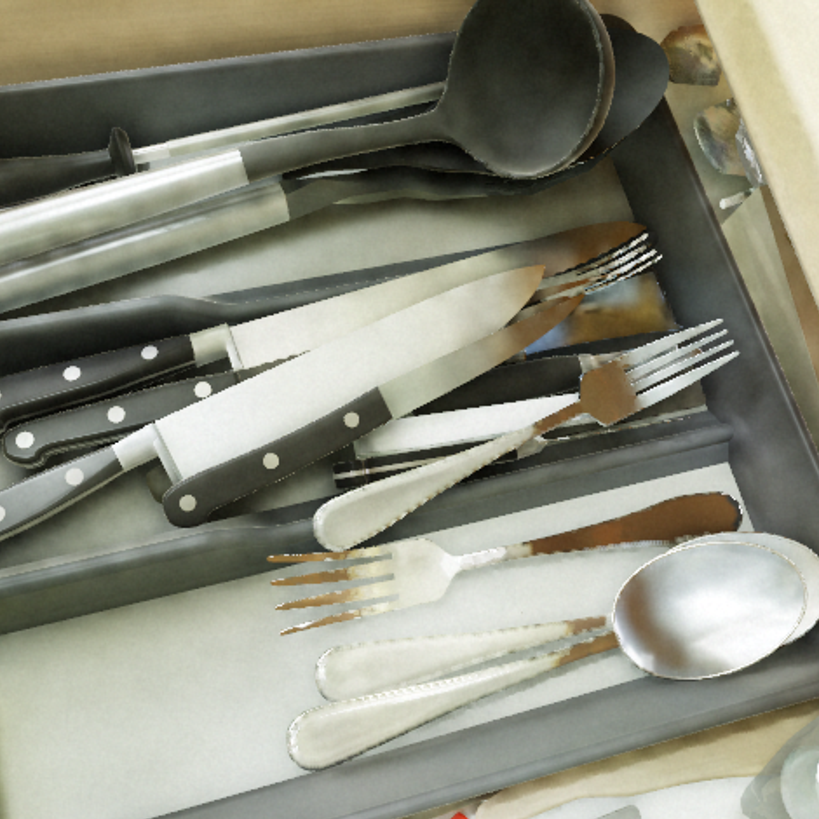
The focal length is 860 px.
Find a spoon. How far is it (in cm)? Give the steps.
Position in the image: (384, 657)
Opposite edges: (315, 678), (611, 614)
Size in pixels = sqrt((611 - 315)^2 + (678 - 614)^2) = 303 px
Actual size: about 13.0 cm
Distance = focal length * actual size / size in pixels = 860 * 13.0 / 303 = 36.9 cm
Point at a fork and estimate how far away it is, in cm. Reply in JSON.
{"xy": [675, 525], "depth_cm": 39.7}
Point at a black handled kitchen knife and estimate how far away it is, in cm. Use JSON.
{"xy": [46, 385], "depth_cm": 36.7}
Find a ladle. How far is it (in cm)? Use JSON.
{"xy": [513, 107], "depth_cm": 42.7}
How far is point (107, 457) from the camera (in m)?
0.36
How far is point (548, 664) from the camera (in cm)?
35.8
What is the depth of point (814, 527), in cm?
38.0
